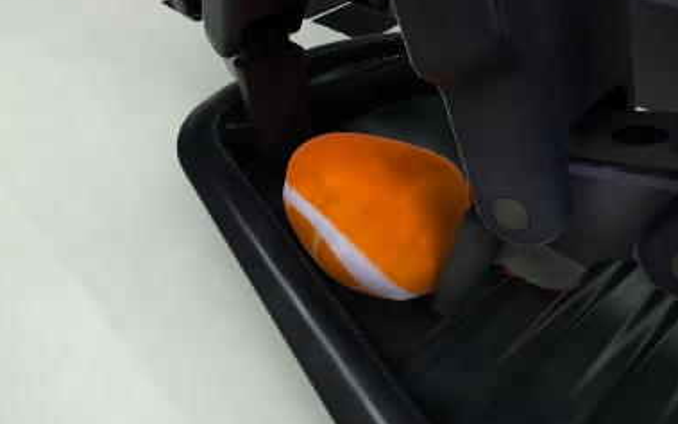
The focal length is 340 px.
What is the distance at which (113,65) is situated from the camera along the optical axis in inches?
7.82

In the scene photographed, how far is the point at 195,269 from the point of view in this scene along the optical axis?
0.117m

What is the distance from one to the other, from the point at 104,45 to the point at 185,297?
19.5 cm

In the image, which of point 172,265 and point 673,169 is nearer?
point 673,169

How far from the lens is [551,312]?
107mm

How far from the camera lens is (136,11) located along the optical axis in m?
0.245

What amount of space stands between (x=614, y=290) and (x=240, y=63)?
5.54 inches

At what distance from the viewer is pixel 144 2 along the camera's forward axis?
255 mm

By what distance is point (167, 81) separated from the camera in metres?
0.190

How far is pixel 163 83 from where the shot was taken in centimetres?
18.8

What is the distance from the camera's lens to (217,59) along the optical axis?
8.11 inches

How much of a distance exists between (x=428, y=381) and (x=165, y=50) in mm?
232

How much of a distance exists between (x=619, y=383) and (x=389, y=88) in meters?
0.148

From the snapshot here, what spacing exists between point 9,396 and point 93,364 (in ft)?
0.068

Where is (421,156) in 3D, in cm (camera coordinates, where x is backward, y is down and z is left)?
(-7.7, -1.3, -1.9)

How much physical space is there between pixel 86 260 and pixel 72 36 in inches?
7.33

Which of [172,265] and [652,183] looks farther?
[172,265]

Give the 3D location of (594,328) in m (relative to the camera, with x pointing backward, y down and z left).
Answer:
(-0.105, 0.036, -0.080)

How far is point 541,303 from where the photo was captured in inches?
4.33

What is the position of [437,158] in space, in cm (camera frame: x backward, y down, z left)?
(-7.9, -1.3, -2.3)
